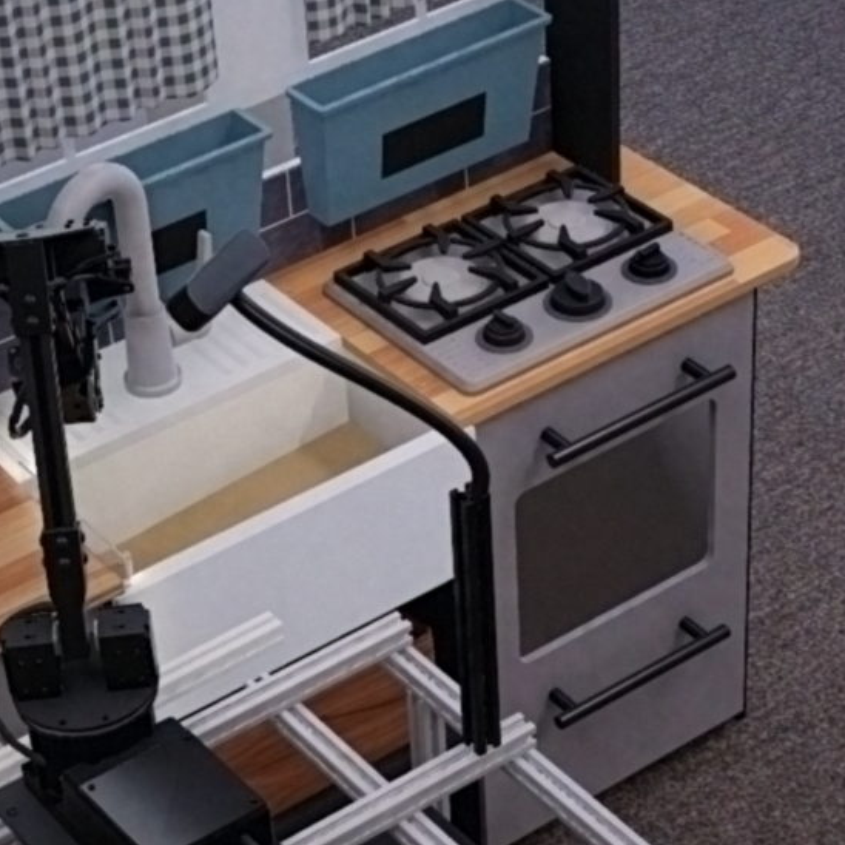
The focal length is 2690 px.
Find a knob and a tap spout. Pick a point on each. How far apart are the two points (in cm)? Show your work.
Knob: pixel (568, 295), depth ≈ 225.8 cm
Tap spout: pixel (91, 184), depth ≈ 208.6 cm
Difference across the image ≈ 39.5 cm
Depth difference = 225.8 − 208.6 = 17.2 cm
Straight-line distance = √(difference across the image² + depth difference²) = √(39.5² + 17.2²) = 43.1 cm
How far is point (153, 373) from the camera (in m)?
2.218
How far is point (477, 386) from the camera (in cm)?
218.8
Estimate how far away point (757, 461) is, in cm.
295.6
